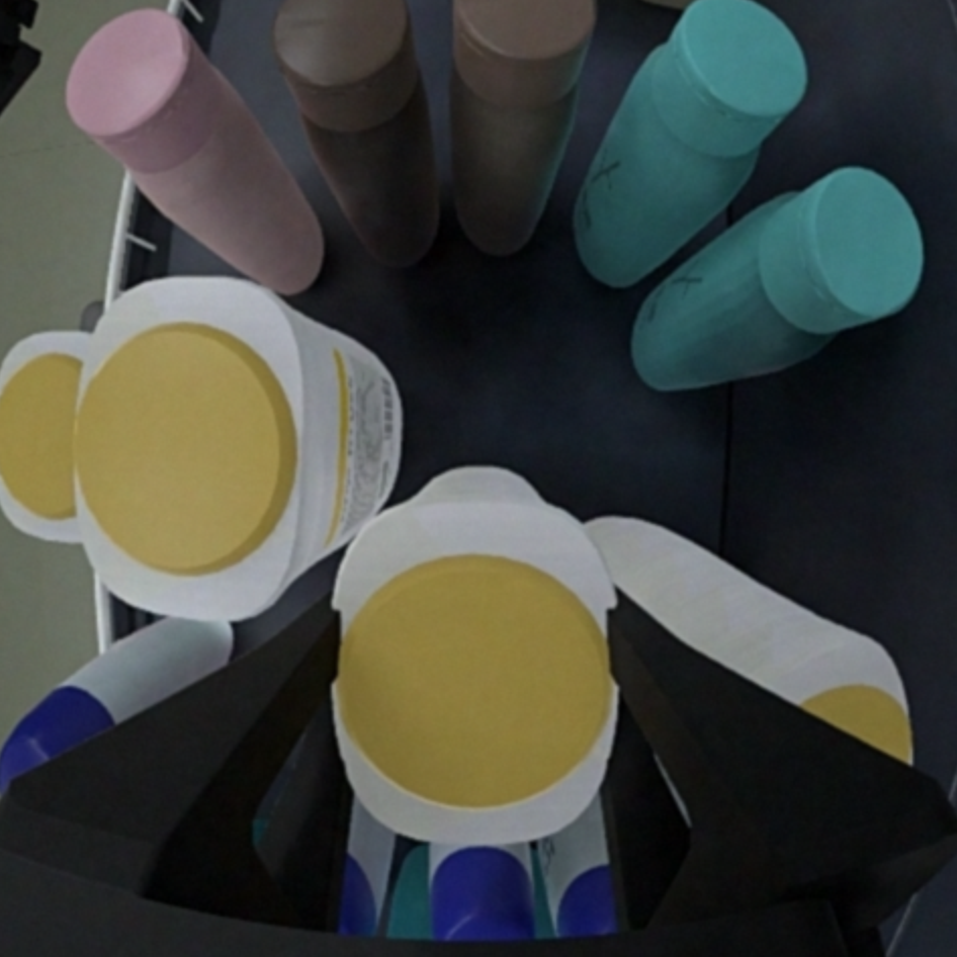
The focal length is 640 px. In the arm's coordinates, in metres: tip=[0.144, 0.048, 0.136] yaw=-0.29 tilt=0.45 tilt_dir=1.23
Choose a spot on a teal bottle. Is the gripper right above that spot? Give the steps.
Teal bottle: at (690, 349)
Going straight down, the gripper lands at: (469, 494)
Offset right in the image ≈ 0.081 m
Offset up in the image ≈ 0.060 m
Image right, in the arm's axes = (cos(yaw), sin(yaw)) = (cos(-0.29), sin(-0.29)) = (0.958, -0.286)
Image up, in the arm's axes = (-sin(yaw), cos(yaw)) = (0.286, 0.958)
Move = offset right * image right + offset up * image up = 0.081 * (0.958, -0.286) + 0.060 * (0.286, 0.958) = (0.095, 0.034) m
Target = tip + move = (0.144, 0.048) + (0.095, 0.034) = (0.239, 0.082) m
Length of the move = sqrt(0.095^2 + 0.034^2) = 0.101 m
Lined up (within 0.02 m)? 0.101 >= 0.02, so no
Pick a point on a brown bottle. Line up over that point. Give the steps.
Brown bottle: at (369, 195)
Going straight down, the gripper lands at: (469, 494)
Offset right in the image ≈ -0.033 m
Offset up in the image ≈ 0.110 m
Image right, in the arm's axes = (cos(yaw), sin(yaw)) = (cos(-0.29), sin(-0.29)) = (0.958, -0.286)
Image up, in the arm's axes = (-sin(yaw), cos(yaw)) = (0.286, 0.958)
Move = offset right * image right + offset up * image up = -0.033 * (0.958, -0.286) + 0.110 * (0.286, 0.958) = (0.000, 0.115) m
Target = tip + move = (0.144, 0.048) + (0.000, 0.115) = (0.144, 0.163) m
Length of the move = sqrt(0.000^2 + 0.115^2) = 0.115 m
Already lined up (within 0.02 m)? 0.115 >= 0.02, so no
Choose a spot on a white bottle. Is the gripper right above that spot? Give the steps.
White bottle: at (349, 480)
Going straight down, the gripper lands at: (469, 494)
Offset right in the image ≈ -0.029 m
Offset up in the image ≈ 0.021 m
Image right, in the arm's axes = (cos(yaw), sin(yaw)) = (cos(-0.29), sin(-0.29)) = (0.958, -0.286)
Image up, in the arm's axes = (-sin(yaw), cos(yaw)) = (0.286, 0.958)
Move = offset right * image right + offset up * image up = -0.029 * (0.958, -0.286) + 0.021 * (0.286, 0.958) = (-0.022, 0.028) m
Target = tip + move = (0.144, 0.048) + (-0.022, 0.028) = (0.122, 0.076) m
Length of the move = sqrt((-0.022)^2 + 0.028^2) = 0.036 m
Lined up (within 0.02 m)? 0.036 >= 0.02, so no
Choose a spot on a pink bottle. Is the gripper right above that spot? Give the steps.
Pink bottle: at (257, 193)
Going straight down, the gripper lands at: (469, 494)
Offset right in the image ≈ -0.070 m
Offset up in the image ≈ 0.112 m
Image right, in the arm's axes = (cos(yaw), sin(yaw)) = (cos(-0.29), sin(-0.29)) = (0.958, -0.286)
Image up, in the arm's axes = (-sin(yaw), cos(yaw)) = (0.286, 0.958)
Move = offset right * image right + offset up * image up = -0.070 * (0.958, -0.286) + 0.112 * (0.286, 0.958) = (-0.035, 0.127) m
Target = tip + move = (0.144, 0.048) + (-0.035, 0.127) = (0.109, 0.175) m
Length of the move = sqrt((-0.035)^2 + 0.127^2) = 0.132 m
Lined up (within 0.02 m)? 0.132 >= 0.02, so no
